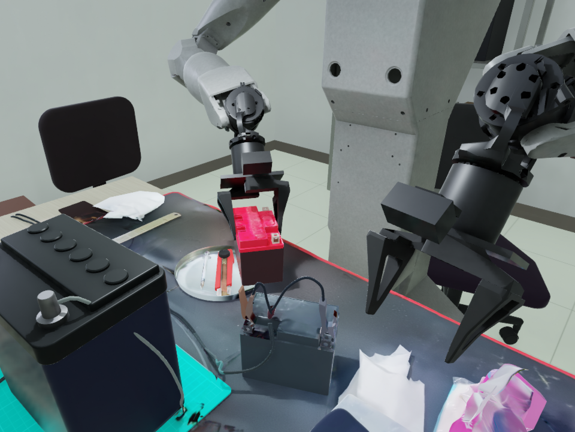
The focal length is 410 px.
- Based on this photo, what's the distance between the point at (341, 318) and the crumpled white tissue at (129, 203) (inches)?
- 22.5 inches
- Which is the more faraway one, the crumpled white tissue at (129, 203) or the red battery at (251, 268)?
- the crumpled white tissue
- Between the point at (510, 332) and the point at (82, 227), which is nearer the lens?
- the point at (82, 227)
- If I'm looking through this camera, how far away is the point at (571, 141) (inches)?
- 13.3 inches
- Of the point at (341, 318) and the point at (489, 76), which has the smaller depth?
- the point at (489, 76)
